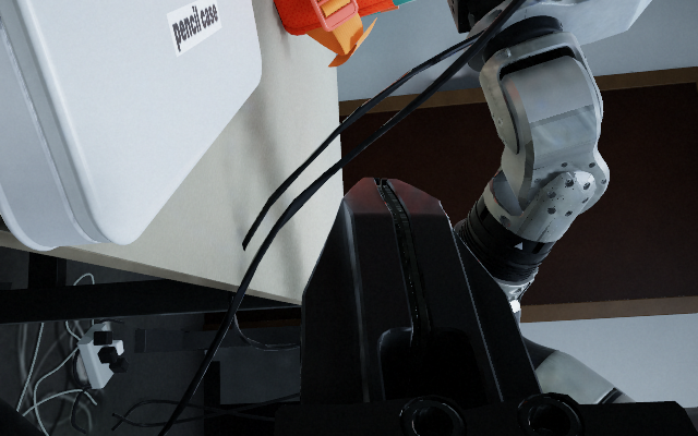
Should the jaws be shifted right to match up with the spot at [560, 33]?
Yep

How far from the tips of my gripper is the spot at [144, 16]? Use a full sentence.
The straight-line distance between the gripper tips and the spot at [144, 16] is 9.8 cm.

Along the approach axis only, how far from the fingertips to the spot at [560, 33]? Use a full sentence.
The axial distance from the jaws to the spot at [560, 33] is 21.7 cm.

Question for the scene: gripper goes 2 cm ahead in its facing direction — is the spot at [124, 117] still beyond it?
Yep

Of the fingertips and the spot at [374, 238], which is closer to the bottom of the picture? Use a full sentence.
The spot at [374, 238] is closer to the bottom edge than the fingertips.

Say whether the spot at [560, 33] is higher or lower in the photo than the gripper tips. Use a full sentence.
In the photo, the spot at [560, 33] appears higher than the gripper tips.

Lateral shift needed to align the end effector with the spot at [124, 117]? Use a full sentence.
With respect to the gripper tips, the lateral displacement of the spot at [124, 117] is 6.5 cm left.

